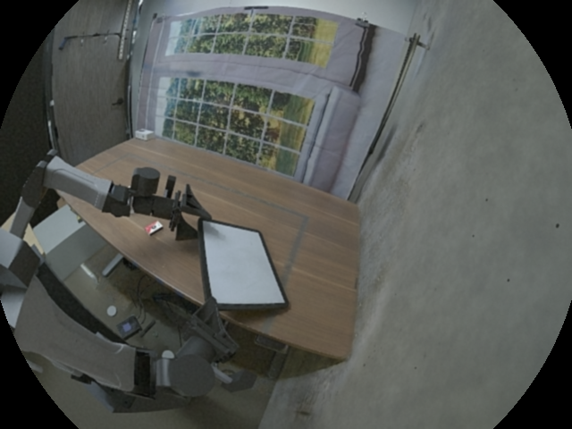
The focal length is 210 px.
The spot at (209, 55) to the whiteboard located at (239, 272), how far in millimeters?
1061
Give me the depth of the whiteboard located at (239, 272). Measure in millimeters.
481
between the spot at (383, 60) and the spot at (209, 55) which is further from camera
spot at (209, 55)
distance from camera to the spot at (353, 324) in millimeters?
481
Which one is closer to the lens, the spot at (326, 342) or the spot at (295, 63), in this image?
spot at (326, 342)
How do the spot at (362, 400) and the spot at (229, 275) compare, which is closer to the camera?
spot at (362, 400)
how far apart the spot at (362, 400) and the spot at (229, 275)
Measure in millimeters.
401
